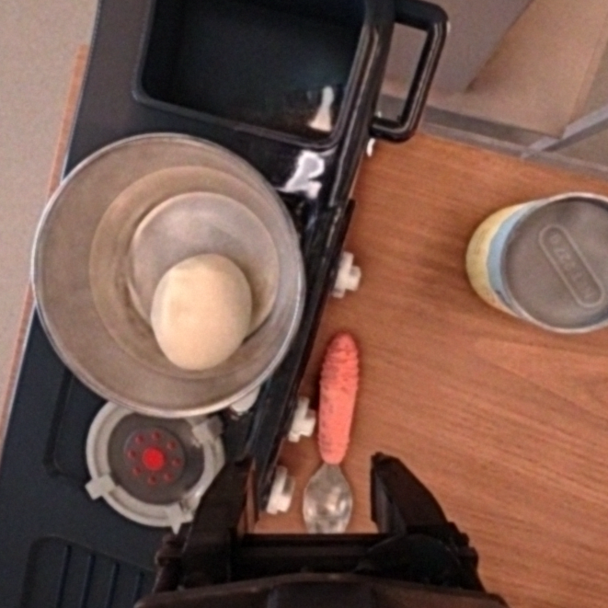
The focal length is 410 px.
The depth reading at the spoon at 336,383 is 25 centimeters.
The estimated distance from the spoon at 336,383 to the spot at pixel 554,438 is 14 centimeters.
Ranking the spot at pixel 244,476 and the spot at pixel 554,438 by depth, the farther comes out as the spot at pixel 554,438.
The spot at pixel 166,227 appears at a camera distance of 21 centimeters.
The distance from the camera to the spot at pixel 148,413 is 18 centimeters.
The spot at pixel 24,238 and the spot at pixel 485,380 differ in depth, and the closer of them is the spot at pixel 485,380.
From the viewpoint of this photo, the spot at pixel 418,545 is 12 centimeters away.
